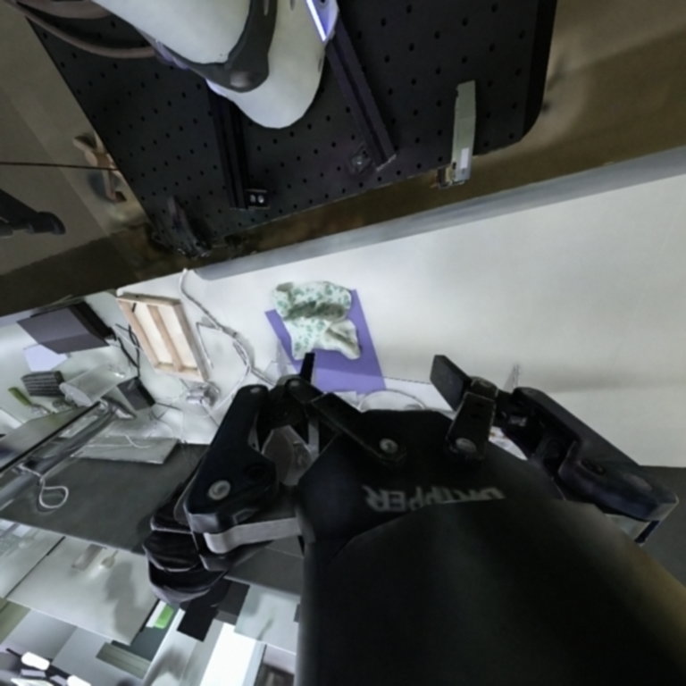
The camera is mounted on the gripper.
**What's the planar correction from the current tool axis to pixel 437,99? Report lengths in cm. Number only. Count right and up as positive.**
11.3, 26.7

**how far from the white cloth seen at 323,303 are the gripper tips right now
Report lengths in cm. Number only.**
38.3

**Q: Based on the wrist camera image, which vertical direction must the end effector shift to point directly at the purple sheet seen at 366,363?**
down

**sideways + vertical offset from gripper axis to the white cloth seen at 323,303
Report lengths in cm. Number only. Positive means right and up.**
-5.3, -3.4

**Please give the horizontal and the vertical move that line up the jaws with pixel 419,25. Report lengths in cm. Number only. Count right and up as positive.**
7.8, 32.9

